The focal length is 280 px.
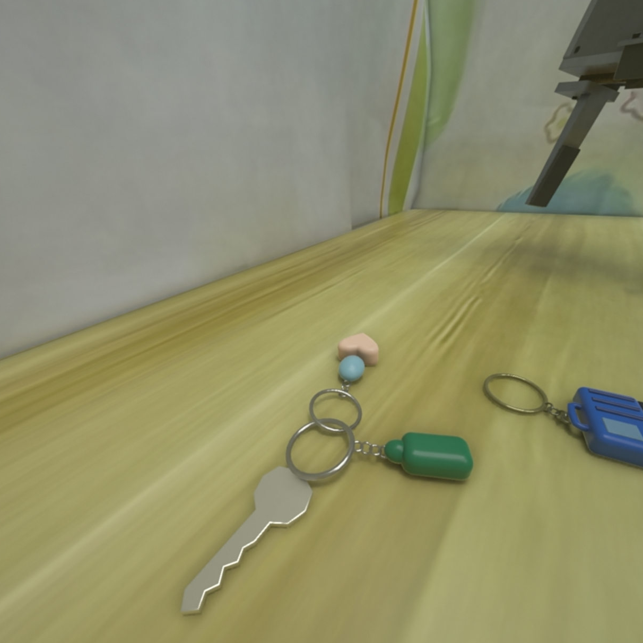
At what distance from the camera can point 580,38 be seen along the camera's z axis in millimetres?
213

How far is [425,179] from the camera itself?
537mm

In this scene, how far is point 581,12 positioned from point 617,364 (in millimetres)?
467

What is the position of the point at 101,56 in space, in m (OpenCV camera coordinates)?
(-0.138, -0.166, 0.180)

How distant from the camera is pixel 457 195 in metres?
0.521

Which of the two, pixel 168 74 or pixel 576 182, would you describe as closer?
pixel 168 74

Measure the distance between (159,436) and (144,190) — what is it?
19.5 centimetres

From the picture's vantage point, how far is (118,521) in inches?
3.62

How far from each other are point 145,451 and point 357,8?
1.477 feet

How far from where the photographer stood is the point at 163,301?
25.1 cm

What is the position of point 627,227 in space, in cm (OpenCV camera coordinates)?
(37.9, -11.5, 34.6)

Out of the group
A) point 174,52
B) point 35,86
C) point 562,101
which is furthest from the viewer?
point 562,101

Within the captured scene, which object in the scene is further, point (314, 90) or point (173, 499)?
point (314, 90)

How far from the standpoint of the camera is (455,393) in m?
0.129

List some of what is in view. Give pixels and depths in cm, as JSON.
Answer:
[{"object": "blue charm", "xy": [613, 417], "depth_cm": 10.0}, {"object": "green keychain charm", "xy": [439, 452], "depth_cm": 9.2}]

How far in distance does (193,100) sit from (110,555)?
287 mm

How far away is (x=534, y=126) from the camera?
40.8cm

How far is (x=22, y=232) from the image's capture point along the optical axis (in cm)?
17.8
